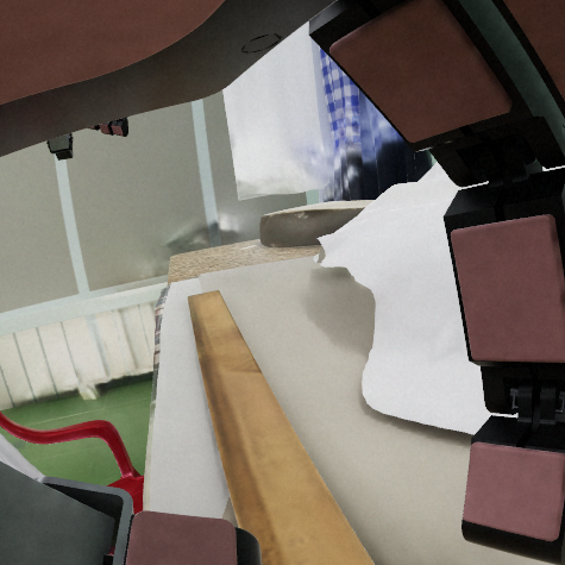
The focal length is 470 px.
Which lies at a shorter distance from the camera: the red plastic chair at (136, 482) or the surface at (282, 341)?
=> I'd say the surface at (282, 341).
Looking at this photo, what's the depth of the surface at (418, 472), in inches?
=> Roughly 6.5 inches from the viewpoint.
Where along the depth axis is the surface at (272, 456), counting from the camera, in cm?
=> The surface at (272, 456) sits about 18.2 centimetres away.
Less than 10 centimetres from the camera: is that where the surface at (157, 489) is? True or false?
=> false
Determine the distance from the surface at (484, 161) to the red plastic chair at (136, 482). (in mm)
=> They're about 1138 millimetres apart.
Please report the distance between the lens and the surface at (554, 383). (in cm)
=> I'd say 8.9 centimetres.
